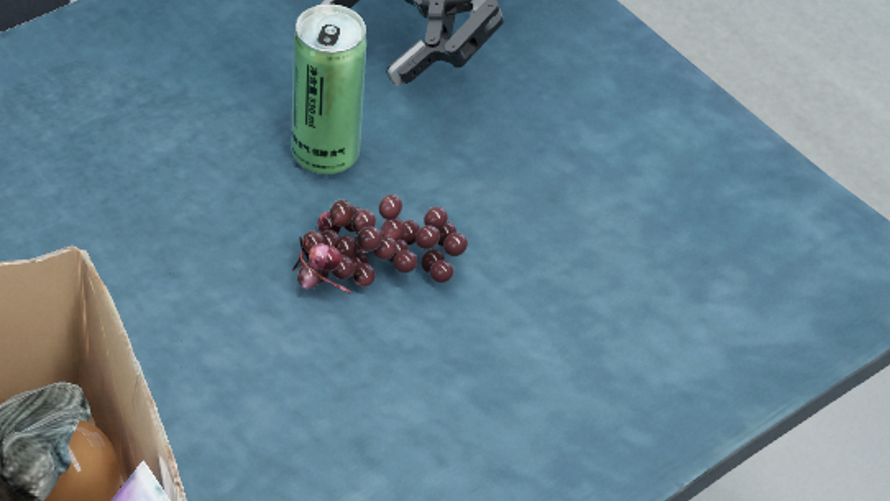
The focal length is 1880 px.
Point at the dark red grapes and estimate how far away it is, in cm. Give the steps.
Pixel: (321, 261)
Edge pixels: (302, 250), (462, 234)
Apparent span = √((462 - 302)² + (250 - 234)²) = 161 px
Real span ≈ 12.8 cm
Depth = focal length · real span / apparent span = 1880 · 12.8 / 161 = 149.5 cm
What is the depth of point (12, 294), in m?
1.307
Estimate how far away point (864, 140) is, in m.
2.773
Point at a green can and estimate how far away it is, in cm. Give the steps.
Pixel: (325, 102)
Edge pixels: (326, 175), (330, 5)
Apparent span = √((330 - 326)² + (175 - 5)²) = 170 px
Real span ≈ 14.7 cm
Depth = focal length · real span / apparent span = 1880 · 14.7 / 170 = 162.6 cm
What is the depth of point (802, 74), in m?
2.850
